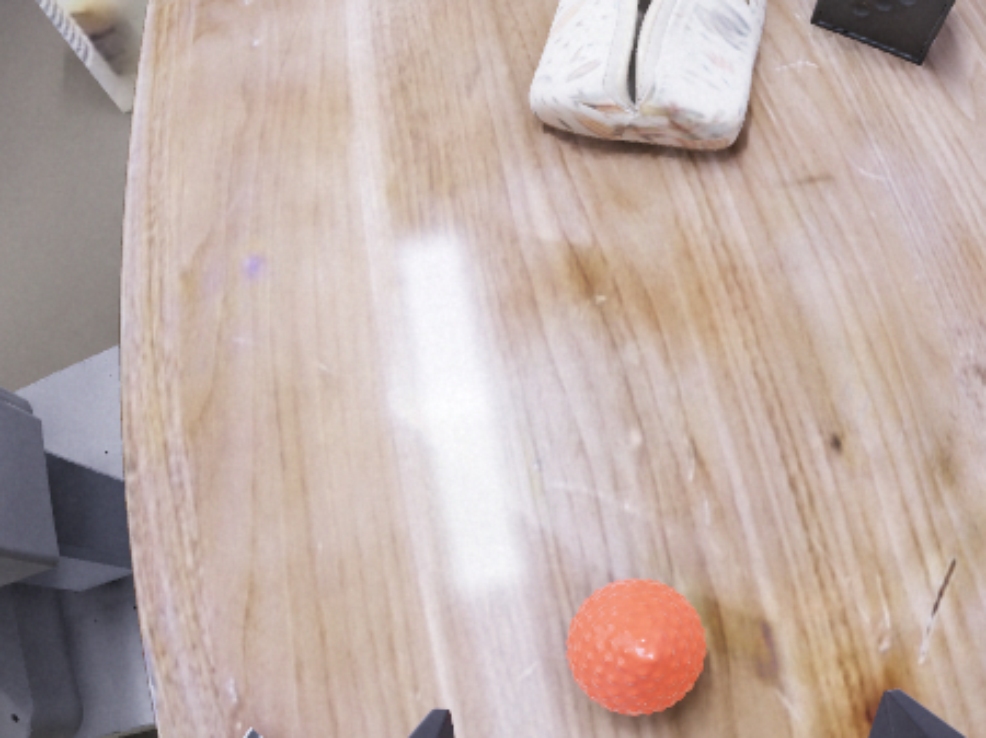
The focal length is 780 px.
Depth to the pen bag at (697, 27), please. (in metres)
0.274 m.

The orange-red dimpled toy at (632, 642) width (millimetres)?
38 mm.

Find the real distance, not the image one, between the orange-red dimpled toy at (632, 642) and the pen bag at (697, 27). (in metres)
0.225 m.

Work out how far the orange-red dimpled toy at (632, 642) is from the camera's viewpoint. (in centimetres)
18.8 cm.

